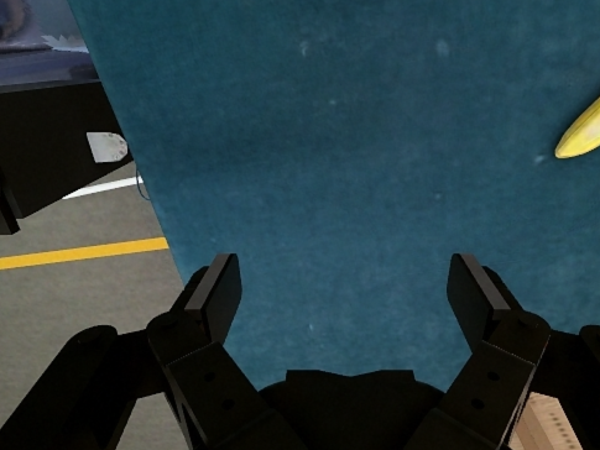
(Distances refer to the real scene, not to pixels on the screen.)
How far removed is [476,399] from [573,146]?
0.39 m

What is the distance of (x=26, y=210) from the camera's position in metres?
0.48

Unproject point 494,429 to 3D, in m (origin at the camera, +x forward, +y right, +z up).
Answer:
(0.064, 0.036, -0.038)

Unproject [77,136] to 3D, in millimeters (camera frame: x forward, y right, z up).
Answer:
(568, -323, 130)

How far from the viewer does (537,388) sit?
95 mm

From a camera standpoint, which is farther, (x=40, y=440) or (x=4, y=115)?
(x=4, y=115)

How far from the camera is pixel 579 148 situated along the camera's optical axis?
0.34m

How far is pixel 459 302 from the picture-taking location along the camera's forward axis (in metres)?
0.13

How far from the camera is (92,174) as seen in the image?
23.51 inches

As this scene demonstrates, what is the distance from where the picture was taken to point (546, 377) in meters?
0.09

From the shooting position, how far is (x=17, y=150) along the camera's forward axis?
47.0 cm

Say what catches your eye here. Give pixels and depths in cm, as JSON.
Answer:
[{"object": "yellow banana", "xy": [596, 126], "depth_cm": 32.9}]

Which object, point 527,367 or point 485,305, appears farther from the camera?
point 485,305

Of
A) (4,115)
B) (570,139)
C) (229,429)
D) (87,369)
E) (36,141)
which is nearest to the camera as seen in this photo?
(229,429)

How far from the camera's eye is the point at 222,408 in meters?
0.07

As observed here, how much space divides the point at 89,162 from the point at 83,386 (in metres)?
0.59

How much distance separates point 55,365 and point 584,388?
0.14 meters
